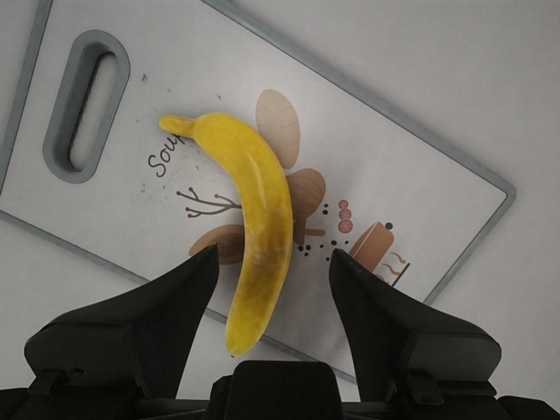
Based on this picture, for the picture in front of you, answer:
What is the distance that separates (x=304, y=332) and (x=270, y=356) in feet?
0.17

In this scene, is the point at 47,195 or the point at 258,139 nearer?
the point at 258,139

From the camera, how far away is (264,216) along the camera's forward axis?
0.12 m

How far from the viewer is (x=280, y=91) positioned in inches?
5.64

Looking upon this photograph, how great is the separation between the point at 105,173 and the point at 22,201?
0.07 metres

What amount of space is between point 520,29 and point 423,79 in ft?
0.24

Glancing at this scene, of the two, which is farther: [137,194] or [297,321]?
[297,321]

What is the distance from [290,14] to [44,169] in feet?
0.71

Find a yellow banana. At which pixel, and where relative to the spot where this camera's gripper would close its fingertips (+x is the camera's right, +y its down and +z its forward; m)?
(274, 215), offset (-0.001, -0.026, 0.001)

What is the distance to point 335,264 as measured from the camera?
0.11 meters

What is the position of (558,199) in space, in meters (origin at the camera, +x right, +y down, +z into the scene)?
(0.236, -0.009, 0.170)

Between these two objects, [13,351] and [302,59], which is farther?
[13,351]

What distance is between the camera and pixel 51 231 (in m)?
0.17

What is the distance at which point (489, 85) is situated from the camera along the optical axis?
0.15 m

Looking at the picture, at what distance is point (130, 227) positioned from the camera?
6.45 inches

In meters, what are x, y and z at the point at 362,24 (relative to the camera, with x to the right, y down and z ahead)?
(0.060, -0.134, 0.145)

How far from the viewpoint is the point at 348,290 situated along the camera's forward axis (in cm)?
9.2

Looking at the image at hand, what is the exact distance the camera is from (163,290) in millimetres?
72
